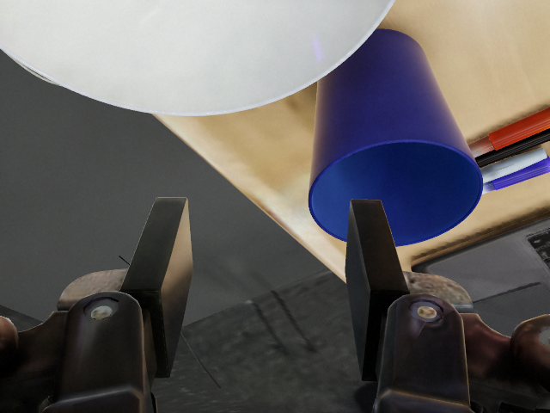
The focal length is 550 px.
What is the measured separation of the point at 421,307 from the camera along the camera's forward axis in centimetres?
8.9

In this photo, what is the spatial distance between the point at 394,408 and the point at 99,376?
0.130 ft

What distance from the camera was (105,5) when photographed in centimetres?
24.3

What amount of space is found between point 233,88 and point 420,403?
20.0cm

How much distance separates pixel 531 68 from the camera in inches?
12.69

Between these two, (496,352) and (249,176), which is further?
(249,176)

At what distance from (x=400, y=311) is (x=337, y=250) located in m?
0.387

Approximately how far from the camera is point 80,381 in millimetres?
75

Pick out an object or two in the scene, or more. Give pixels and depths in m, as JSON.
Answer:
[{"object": "red marker", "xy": [481, 143], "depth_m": 0.361}]

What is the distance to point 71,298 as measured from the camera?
0.100 m

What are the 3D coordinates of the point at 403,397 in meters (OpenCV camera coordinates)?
(0.016, 0.023, 0.068)

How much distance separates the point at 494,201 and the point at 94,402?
40.3 centimetres

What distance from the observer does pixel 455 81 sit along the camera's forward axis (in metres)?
0.329

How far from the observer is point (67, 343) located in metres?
0.081

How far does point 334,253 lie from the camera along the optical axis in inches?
18.75

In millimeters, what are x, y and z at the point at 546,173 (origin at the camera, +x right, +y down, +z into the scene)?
(196, -24, 396)

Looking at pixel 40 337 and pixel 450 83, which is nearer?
pixel 40 337

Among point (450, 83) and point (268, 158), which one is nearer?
point (450, 83)
